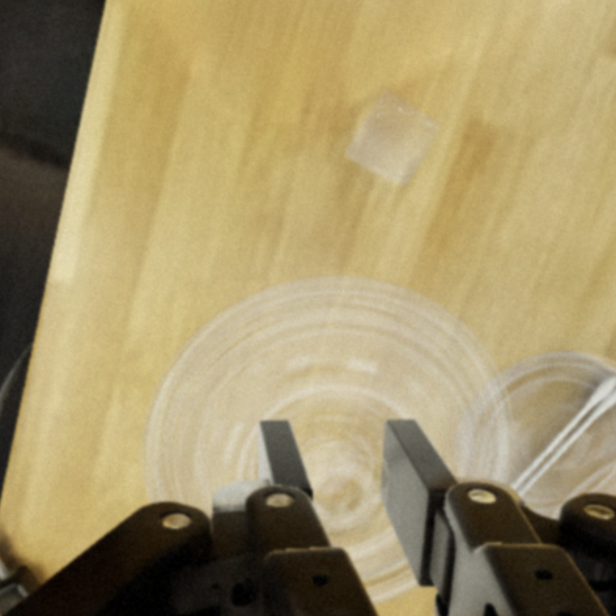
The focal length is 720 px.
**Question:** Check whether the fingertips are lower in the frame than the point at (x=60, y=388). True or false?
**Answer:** True.

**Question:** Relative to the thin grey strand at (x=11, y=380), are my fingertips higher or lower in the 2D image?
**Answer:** Lower.

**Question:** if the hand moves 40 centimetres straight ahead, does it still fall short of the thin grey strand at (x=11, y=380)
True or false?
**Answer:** False.

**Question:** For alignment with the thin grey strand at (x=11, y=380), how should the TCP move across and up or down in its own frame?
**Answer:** Left: 13.8 centimetres / down: 5.4 centimetres.

